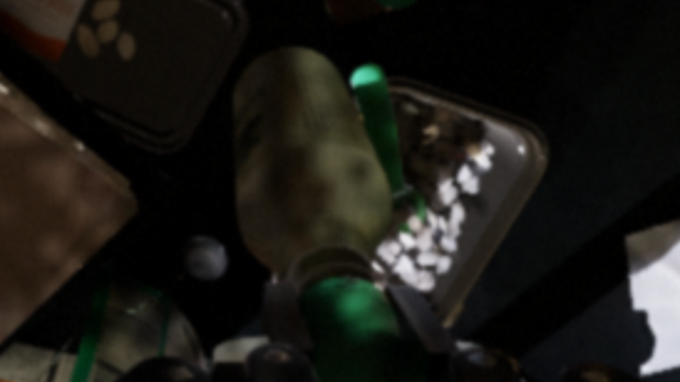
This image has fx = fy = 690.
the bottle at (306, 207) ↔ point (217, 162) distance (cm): 33
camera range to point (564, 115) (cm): 54
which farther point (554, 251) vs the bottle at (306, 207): point (554, 251)
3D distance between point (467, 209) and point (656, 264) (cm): 20
